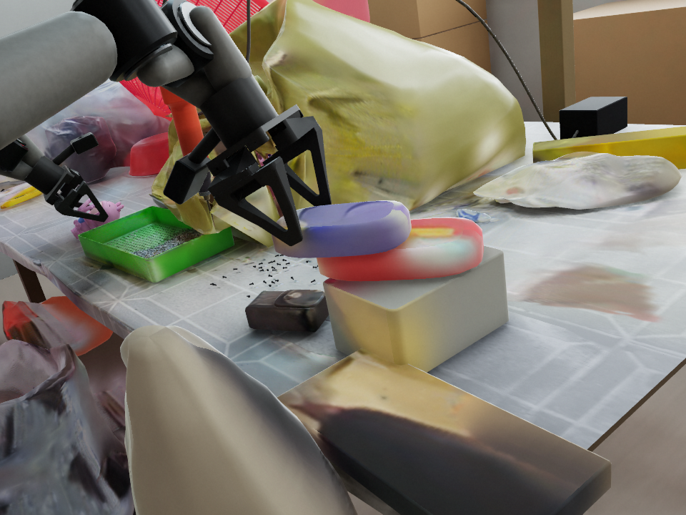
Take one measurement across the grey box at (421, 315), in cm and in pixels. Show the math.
True size ≈ 16.6 cm
Edges: (333, 334), (507, 298)
Size in the image = √((507 - 333)² + (334 - 298)²) = 178 px
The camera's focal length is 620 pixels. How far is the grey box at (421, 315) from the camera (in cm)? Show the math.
Depth = focal length × true size / size in the image = 620 × 16.6 / 178 = 57.8 cm
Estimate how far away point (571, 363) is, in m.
0.515
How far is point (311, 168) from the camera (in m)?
0.884
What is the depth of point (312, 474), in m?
0.412
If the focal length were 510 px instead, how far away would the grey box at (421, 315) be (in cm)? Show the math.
Depth = focal length × true size / size in the image = 510 × 16.6 / 178 = 47.6 cm
